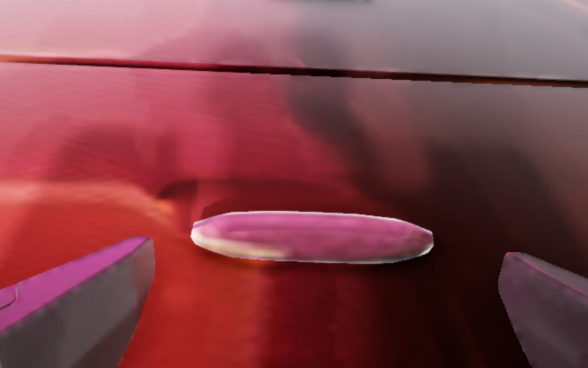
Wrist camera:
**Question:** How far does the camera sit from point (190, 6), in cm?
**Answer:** Approximately 31.4 centimeters.

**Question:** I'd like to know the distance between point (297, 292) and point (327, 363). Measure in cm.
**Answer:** Approximately 2.5 centimeters.

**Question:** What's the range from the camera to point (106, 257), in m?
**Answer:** Approximately 0.091 meters.

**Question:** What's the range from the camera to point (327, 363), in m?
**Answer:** Approximately 0.123 meters.

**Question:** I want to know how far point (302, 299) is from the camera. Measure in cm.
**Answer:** Approximately 13.9 centimeters.

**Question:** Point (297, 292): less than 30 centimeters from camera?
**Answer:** Yes.

